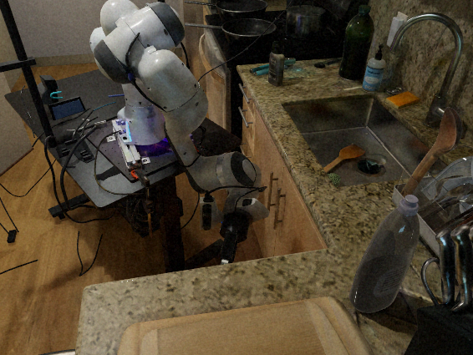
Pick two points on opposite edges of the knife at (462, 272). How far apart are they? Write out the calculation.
Real span ≈ 12.8 cm
Endpoints: (462, 224), (462, 312)
Span in the image = 312 - 224 = 88 px
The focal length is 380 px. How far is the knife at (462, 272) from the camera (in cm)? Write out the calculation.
Distance from the camera = focal length * real span / span in the image = 380 * 12.8 / 88 = 55.3 cm
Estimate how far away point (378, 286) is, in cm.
70.0
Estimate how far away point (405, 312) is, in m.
0.753
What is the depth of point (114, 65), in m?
0.823
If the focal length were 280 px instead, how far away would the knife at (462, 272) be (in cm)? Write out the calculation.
Distance from the camera = focal length * real span / span in the image = 280 * 12.8 / 88 = 40.7 cm
